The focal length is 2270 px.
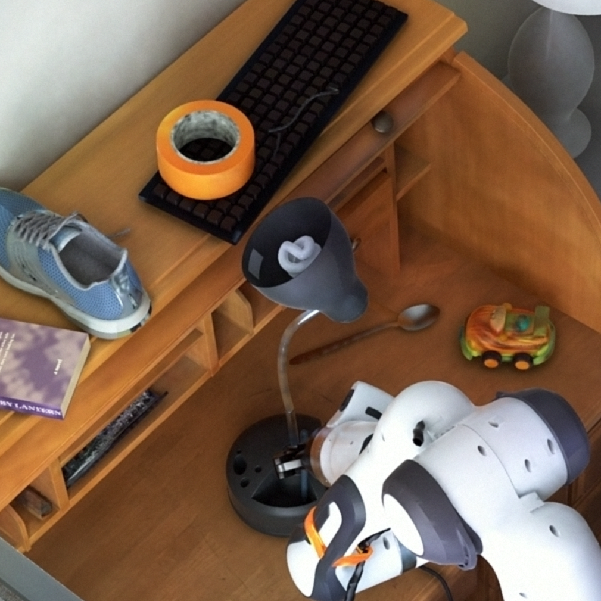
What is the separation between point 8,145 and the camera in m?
2.754

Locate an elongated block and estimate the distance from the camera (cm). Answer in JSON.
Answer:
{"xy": [33, 503], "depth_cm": 282.1}

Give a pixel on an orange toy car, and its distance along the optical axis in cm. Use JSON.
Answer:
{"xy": [512, 343], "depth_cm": 309.7}

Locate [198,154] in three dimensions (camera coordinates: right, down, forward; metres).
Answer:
(-0.126, -0.180, 2.797)

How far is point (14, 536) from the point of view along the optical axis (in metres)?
2.796

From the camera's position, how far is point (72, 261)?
2.687m

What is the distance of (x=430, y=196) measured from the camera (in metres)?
3.206

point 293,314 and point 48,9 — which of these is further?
point 293,314

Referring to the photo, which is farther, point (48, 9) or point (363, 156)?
point (363, 156)

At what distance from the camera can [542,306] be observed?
311.0 centimetres

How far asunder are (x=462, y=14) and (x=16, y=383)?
1196mm

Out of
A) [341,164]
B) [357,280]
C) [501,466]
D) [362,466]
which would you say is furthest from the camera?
[341,164]

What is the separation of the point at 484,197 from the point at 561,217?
0.136 meters

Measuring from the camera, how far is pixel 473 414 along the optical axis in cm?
226.2

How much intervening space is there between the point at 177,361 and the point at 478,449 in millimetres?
833

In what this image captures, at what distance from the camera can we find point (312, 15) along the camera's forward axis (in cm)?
292.6

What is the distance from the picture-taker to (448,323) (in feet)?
10.429

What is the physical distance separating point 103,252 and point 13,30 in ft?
0.916

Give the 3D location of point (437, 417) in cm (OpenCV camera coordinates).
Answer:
(13.8, 11.8, 228.7)
